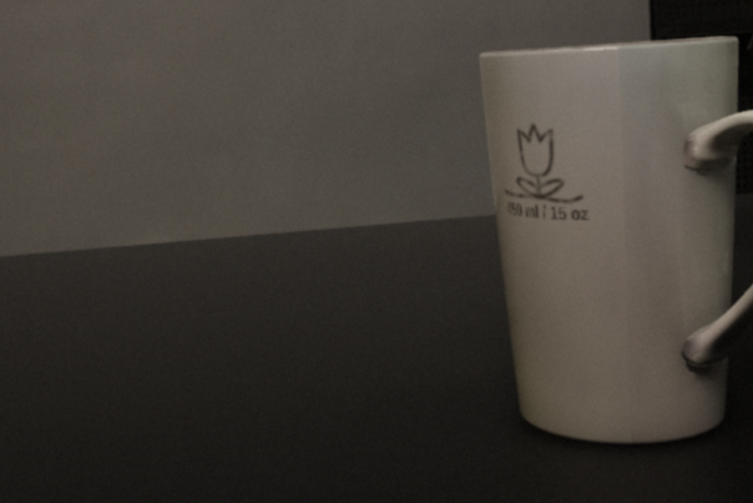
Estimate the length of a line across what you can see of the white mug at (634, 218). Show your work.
Physical span ≈ 12.8 cm
Endpoints: (623, 42), (650, 444)
Span in pixels = √((650 − 623)² + (444 − 42)²) = 403 px
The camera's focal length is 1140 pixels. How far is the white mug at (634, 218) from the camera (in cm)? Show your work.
Distance = focal length × physical span ÷ span in pixels = 1140 × 12.8 ÷ 403 = 36.2 cm
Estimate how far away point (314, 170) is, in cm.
132.3
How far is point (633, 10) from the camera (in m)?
1.366
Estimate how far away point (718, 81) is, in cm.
35.6
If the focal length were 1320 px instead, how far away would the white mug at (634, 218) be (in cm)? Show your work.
Distance = focal length × physical span ÷ span in pixels = 1320 × 12.8 ÷ 403 = 41.9 cm
